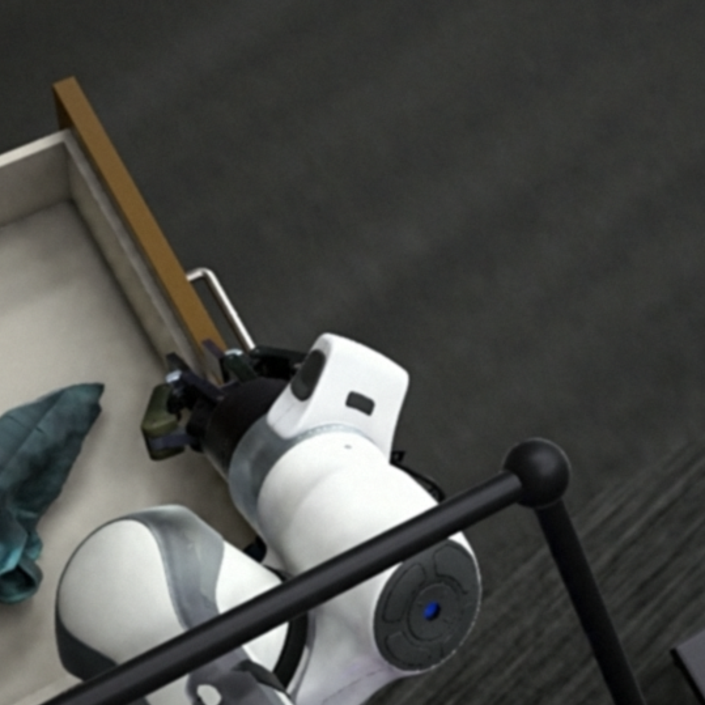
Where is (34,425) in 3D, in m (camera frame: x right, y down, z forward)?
(-0.252, 0.058, 1.002)

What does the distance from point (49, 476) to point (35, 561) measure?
7.1cm

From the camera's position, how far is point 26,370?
106.4cm

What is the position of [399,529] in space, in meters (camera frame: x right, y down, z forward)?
(0.021, 0.079, 0.554)

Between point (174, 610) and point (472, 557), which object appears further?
point (472, 557)

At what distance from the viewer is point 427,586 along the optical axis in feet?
2.095

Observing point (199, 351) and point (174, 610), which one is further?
point (199, 351)

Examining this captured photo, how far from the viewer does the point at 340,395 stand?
0.741 meters

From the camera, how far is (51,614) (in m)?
0.999

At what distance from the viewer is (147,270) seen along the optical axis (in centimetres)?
100.0

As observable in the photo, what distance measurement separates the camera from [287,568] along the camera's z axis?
70.5 cm

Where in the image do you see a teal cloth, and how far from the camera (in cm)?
(15,461), 96.0 cm

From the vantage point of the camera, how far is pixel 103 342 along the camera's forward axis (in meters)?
1.081

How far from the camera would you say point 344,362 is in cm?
74.0

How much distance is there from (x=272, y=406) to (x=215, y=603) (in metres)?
0.177

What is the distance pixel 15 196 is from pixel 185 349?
0.219 meters
